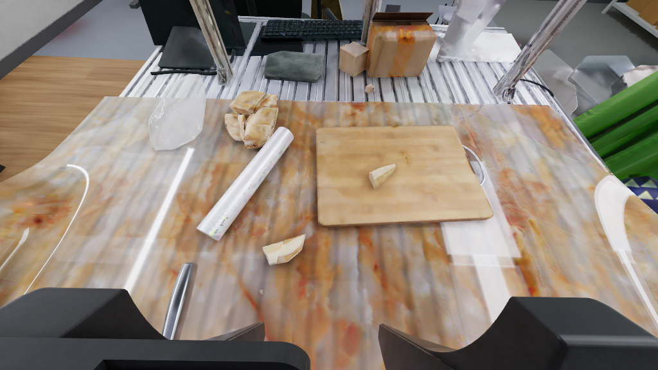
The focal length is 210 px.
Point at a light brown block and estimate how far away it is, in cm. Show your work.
Pixel: (351, 56)
Edge pixels: (339, 56), (366, 61)
Apparent span = √((366 - 339)² + (61 - 56)²) = 27 px
Real span ≈ 8.0 cm
Distance from the camera = focal length · real span / apparent span = 210 · 8.0 / 27 = 62.2 cm
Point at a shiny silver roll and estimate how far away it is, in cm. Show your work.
Pixel: (227, 211)
Edge pixels: (206, 235), (291, 132)
Apparent span = √((291 - 206)² + (235 - 132)²) = 134 px
Real span ≈ 25.6 cm
Distance from the camera = focal length · real span / apparent span = 210 · 25.6 / 134 = 40.1 cm
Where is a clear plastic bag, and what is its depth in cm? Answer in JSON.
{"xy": [168, 125], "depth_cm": 46.0}
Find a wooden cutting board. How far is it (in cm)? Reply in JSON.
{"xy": [427, 196], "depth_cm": 41.9}
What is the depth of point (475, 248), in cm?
38.7
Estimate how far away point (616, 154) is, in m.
1.141
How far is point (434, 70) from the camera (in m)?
0.658
